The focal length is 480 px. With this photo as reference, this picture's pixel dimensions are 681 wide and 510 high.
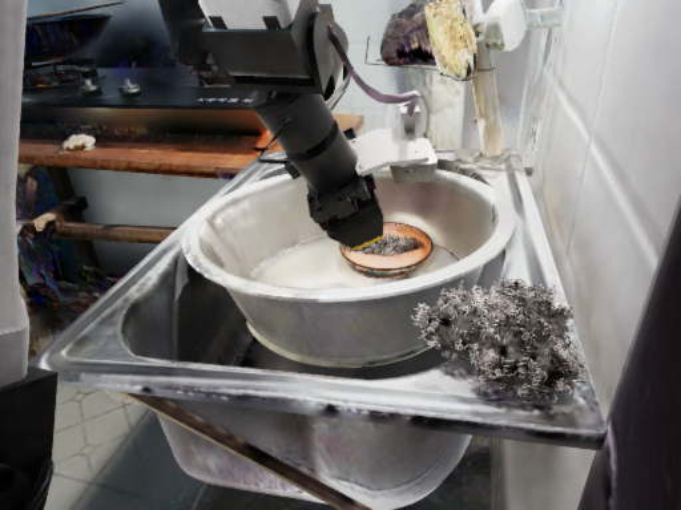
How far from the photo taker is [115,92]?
970 millimetres

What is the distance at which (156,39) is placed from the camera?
3.975ft

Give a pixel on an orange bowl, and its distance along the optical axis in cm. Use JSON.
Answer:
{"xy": [387, 268], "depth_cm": 59.6}

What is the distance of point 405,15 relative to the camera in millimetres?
661

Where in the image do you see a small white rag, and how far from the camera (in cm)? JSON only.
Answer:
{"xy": [83, 142], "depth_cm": 93.0}

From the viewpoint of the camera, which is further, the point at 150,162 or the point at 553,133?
the point at 150,162

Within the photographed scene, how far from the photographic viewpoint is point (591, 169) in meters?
0.418

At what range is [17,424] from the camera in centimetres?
14.8

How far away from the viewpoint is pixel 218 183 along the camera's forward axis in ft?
4.532

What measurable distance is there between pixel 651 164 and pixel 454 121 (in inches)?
29.36

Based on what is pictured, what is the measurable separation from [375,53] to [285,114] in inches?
32.14

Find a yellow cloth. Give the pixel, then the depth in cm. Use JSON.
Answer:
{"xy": [443, 35], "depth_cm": 55.6}

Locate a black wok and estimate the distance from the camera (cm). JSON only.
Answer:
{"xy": [52, 29], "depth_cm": 96.9}

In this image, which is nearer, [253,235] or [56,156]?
[253,235]

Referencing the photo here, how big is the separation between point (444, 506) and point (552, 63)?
0.905m

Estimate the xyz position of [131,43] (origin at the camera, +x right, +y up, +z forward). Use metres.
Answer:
(-0.534, 0.540, 1.230)

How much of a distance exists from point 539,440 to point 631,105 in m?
0.227

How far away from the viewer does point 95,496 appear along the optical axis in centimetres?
109.0

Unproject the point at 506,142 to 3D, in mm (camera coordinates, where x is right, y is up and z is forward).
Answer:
(399, 271, 1163)

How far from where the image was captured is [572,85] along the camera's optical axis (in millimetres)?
530

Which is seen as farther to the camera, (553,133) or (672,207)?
(553,133)

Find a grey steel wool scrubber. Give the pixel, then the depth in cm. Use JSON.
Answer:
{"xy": [393, 247], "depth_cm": 64.6}
